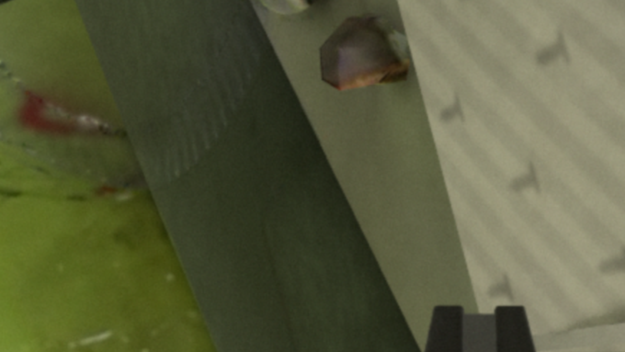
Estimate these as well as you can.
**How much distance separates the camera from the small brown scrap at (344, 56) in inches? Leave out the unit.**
18.7

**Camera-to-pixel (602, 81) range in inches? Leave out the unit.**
7.8

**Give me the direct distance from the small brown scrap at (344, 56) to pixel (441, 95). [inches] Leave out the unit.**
8.6

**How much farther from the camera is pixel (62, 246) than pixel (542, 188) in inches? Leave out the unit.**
32.7

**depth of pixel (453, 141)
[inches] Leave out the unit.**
10.3

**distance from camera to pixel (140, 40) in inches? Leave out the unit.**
39.6

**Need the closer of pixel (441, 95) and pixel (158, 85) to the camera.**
pixel (441, 95)

